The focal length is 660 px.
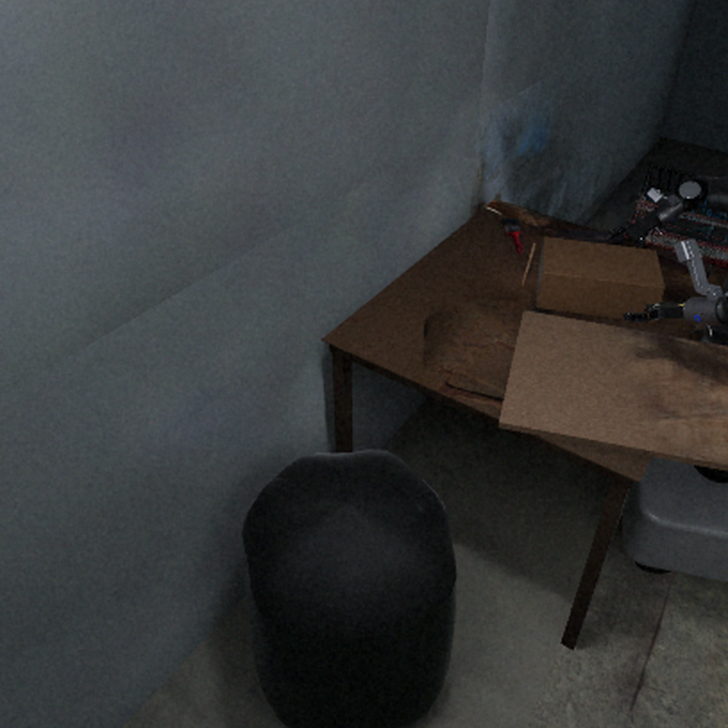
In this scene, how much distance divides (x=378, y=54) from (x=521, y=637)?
59.11 inches

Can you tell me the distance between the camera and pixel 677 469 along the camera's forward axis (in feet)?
6.096

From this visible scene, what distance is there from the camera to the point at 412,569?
51.98 inches

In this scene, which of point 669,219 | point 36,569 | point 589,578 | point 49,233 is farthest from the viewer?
point 669,219

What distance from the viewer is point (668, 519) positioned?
173.4 cm

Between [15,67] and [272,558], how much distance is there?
3.116ft

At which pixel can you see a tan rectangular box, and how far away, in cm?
(623, 274), 163.7 cm

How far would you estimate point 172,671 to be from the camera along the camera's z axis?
5.672ft

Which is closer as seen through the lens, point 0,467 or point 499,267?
point 0,467

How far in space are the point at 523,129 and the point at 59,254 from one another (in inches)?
70.54

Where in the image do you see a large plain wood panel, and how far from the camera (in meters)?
[639, 414], 1.393 meters

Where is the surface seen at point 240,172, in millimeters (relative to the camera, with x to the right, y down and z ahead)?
(-228, -364, 1224)

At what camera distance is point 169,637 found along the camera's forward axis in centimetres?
165.6

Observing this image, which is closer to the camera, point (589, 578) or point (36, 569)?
point (36, 569)

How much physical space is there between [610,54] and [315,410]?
2.258 meters

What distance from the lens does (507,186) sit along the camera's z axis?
241.5 centimetres

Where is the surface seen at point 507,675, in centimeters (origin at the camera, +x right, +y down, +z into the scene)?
(36.5, 76.7, 170.3)

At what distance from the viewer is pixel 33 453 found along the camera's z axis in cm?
111.2

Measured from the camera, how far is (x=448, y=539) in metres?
1.431

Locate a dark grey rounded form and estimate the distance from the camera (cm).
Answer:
(371, 546), 133.6 cm
